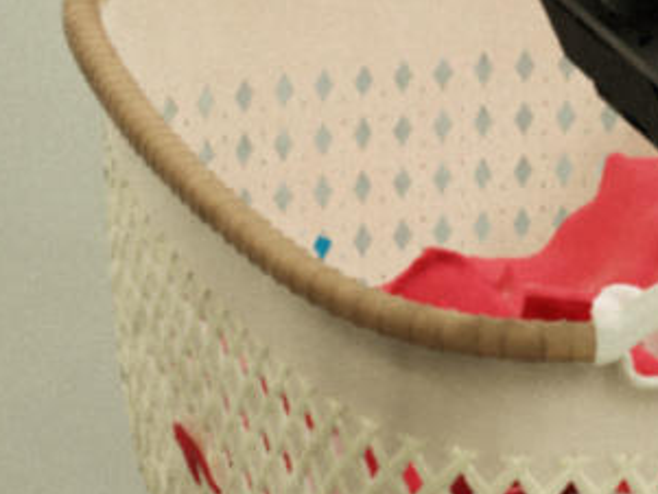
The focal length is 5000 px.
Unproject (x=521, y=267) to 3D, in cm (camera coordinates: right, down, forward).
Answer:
(5.5, 0.6, 143.5)

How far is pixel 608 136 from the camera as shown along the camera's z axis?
4.843ft

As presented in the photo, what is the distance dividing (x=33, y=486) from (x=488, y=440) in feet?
2.241

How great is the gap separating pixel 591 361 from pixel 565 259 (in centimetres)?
25.4

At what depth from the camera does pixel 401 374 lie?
1.201 m

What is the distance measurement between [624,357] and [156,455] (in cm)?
21.7

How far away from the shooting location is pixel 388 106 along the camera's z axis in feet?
4.777

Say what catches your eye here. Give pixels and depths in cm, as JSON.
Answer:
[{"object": "laundry basket", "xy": [173, 224], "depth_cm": 130.1}]

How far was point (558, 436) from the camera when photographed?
1.197 m

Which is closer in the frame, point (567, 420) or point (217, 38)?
point (567, 420)

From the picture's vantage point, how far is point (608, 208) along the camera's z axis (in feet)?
4.677

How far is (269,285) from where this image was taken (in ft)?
4.068

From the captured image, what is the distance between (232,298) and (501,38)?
22.2 centimetres

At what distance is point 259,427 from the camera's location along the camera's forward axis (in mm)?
1266

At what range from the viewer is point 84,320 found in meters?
2.008

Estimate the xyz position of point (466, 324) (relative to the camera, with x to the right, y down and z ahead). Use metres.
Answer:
(0.032, 0.018, 1.177)
